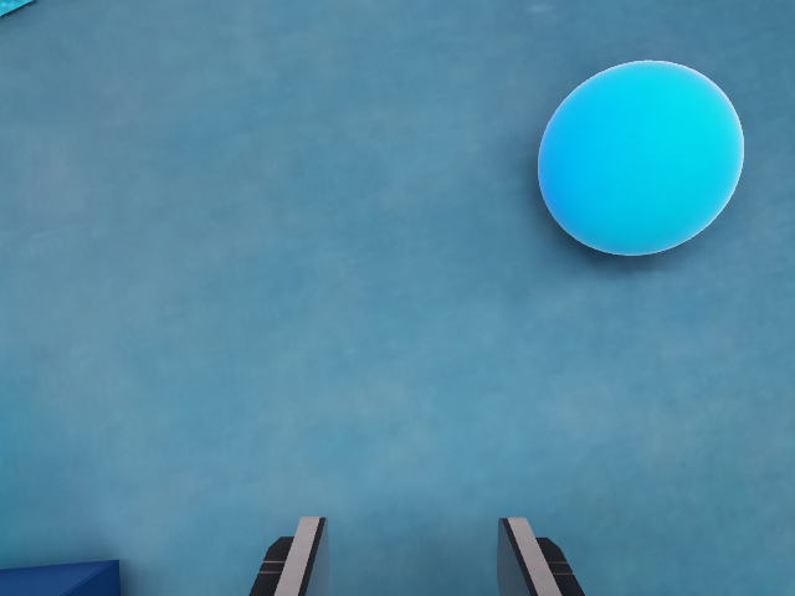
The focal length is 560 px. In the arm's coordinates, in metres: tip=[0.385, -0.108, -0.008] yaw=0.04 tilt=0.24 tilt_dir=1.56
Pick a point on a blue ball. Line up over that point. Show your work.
Blue ball: at (636, 153)
Spot straight below the gripper: (407, 502)
Offset right in the image ≈ 0.063 m
Offset up in the image ≈ 0.111 m
Image right, in the arm's axes = (cos(yaw), sin(yaw)) = (cos(0.04), sin(0.04)) = (0.999, 0.040)
Image up, in the arm's axes = (-sin(yaw), cos(yaw)) = (-0.040, 0.999)
Move = offset right × image right + offset up × image up = 0.063 × (0.999, 0.040) + 0.111 × (-0.040, 0.999) = (0.058, 0.113) m
New position = tip + move = (0.385, -0.108) + (0.058, 0.113) = (0.443, 0.005) m
Length of the move = √(0.058² + 0.113²) = 0.127 m
Lined up before moving (within 0.02 m)? 0.127 ≥ 0.02, so no
